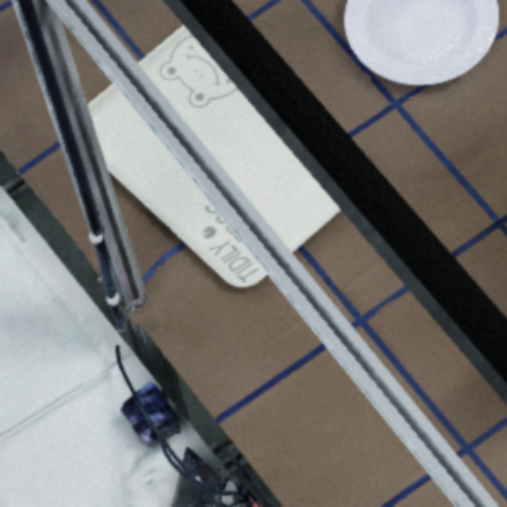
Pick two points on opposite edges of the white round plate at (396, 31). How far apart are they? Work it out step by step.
Real span ≈ 22.0 cm
Opposite edges: (344, 17), (498, 17)
Span in pixels = 498 - 344 = 154 px
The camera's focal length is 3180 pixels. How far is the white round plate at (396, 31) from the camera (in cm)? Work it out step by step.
Depth = focal length * real span / span in pixels = 3180 * 22.0 / 154 = 454.3 cm
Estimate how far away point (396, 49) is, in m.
4.54
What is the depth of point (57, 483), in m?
4.34
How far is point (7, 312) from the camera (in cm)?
446.6
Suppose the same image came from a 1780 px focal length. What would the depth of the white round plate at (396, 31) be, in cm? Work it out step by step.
Depth = focal length * real span / span in pixels = 1780 * 22.0 / 154 = 254.3 cm
